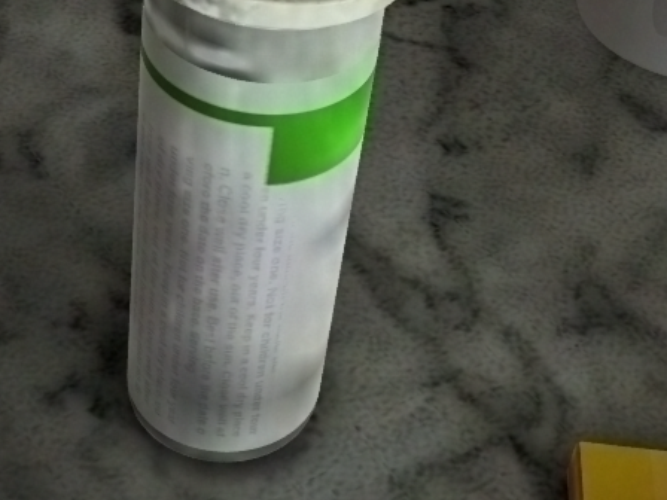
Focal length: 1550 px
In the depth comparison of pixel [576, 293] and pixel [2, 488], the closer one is pixel [2, 488].
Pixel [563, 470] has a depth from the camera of 0.23 m.
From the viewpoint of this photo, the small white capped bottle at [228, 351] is 0.21 m away.
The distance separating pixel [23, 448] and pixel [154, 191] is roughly 0.05 m.
